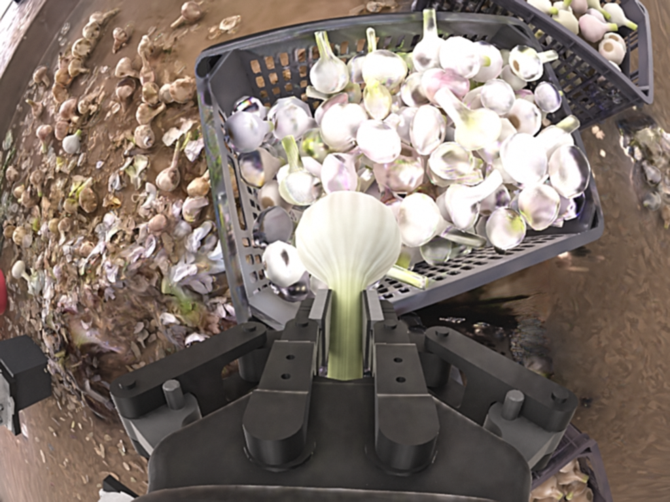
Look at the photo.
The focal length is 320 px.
From the peeled garlic bulb seen at (353,227), how far is the spot at pixel (481,25)?
A: 0.125 m B: 0.343 m C: 0.207 m
B

The peeled garlic bulb seen at (353,227) and the spot at pixel (199,299): which is further from the camera?
A: the peeled garlic bulb seen at (353,227) B: the spot at pixel (199,299)
B

What is the distance between the camera and the spot at pixel (84,63)?
A: 0.401 m B: 0.577 m
B

Camera-to-spot at pixel (261,61) range?
A: 0.295 m B: 0.184 m C: 0.115 m D: 0.474 m
A

If you measured straight from the spot at pixel (261,61) to the spot at pixel (84,63) with a ruler, what would you get?
A: 1.660 m B: 2.469 m C: 0.750 m D: 1.116 m
C

